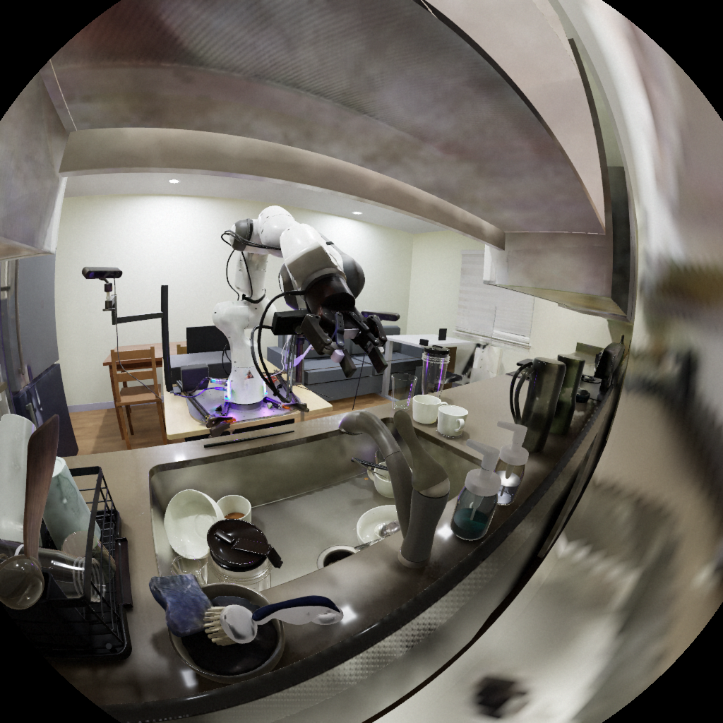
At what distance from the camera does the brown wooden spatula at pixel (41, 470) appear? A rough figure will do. Estimated at 13 centimetres.
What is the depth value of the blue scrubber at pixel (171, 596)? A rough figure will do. About 20 centimetres from the camera.
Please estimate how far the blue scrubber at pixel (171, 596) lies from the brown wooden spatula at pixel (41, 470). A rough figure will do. Roughly 19 centimetres.
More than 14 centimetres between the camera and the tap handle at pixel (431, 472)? Yes.
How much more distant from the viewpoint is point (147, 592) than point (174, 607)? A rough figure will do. About 5 centimetres.
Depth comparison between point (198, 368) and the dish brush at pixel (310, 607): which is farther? Looks like point (198, 368).
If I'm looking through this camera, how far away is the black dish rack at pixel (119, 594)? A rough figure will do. About 21 centimetres.
